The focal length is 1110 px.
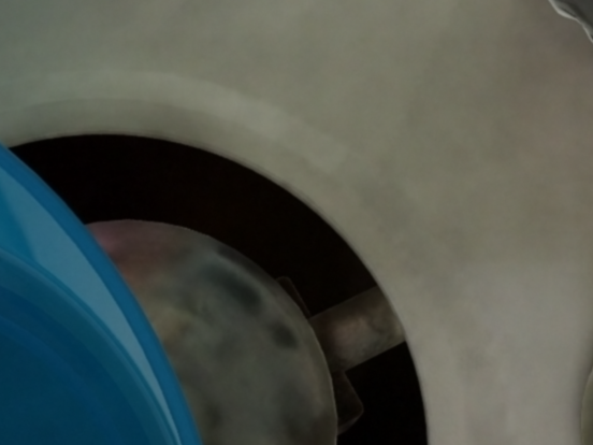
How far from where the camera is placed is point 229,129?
0.192m

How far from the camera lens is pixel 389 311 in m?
0.195

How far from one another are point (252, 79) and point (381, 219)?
0.035m

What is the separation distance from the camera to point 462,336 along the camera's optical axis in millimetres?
184

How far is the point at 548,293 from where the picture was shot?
0.191m

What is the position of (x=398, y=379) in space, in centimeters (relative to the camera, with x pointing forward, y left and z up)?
(23.9, -2.1, -3.3)

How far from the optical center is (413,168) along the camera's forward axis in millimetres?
196

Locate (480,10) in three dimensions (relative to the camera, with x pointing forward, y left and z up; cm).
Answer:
(21.1, -3.4, 3.9)

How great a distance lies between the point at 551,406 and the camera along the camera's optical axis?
183mm

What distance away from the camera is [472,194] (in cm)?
19.6

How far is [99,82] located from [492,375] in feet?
0.273

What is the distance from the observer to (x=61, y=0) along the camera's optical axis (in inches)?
7.88

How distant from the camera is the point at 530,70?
0.681 feet

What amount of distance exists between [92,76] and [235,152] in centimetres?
2.9

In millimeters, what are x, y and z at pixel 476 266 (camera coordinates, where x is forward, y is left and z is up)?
(191, -30, -7)
